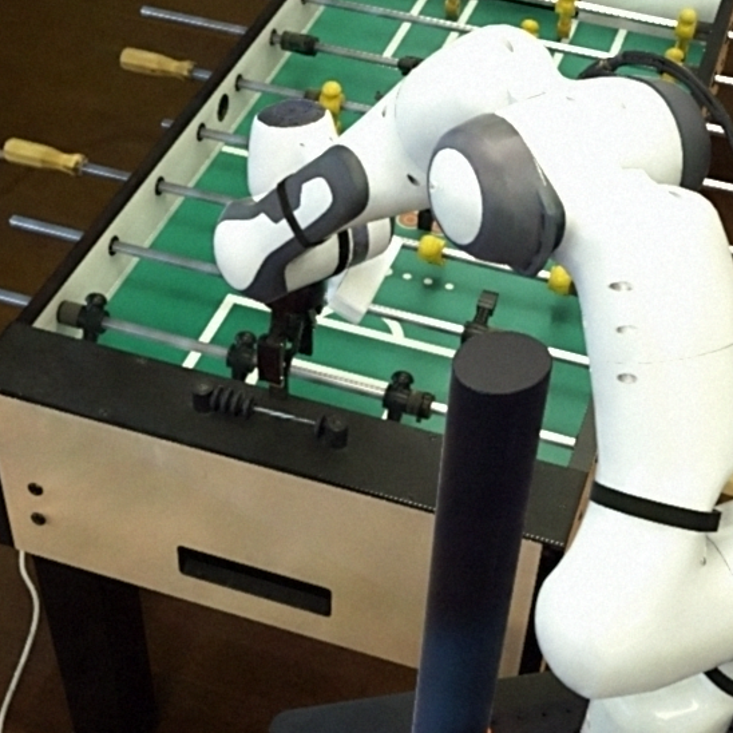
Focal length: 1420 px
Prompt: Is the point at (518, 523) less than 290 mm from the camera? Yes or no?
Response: no

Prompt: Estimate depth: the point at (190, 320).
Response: 1956 mm

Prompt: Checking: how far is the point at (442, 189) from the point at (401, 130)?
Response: 155 mm

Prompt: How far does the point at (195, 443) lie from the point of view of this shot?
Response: 1625 mm

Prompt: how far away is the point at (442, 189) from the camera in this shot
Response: 990 mm

